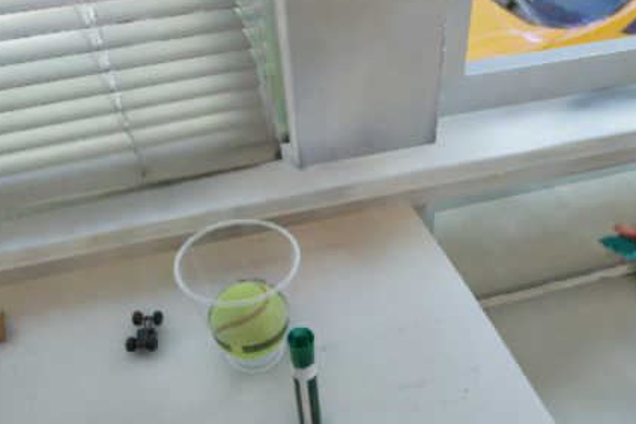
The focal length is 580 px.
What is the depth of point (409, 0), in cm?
51.5
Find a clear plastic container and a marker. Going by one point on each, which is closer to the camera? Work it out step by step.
Clear plastic container: pixel (235, 262), depth ≈ 49.5 cm
Marker: pixel (304, 379), depth ≈ 38.9 cm
Comparison: 38.9 < 49.5
Closer to the camera: marker
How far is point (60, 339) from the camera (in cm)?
53.1
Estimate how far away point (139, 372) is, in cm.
50.0
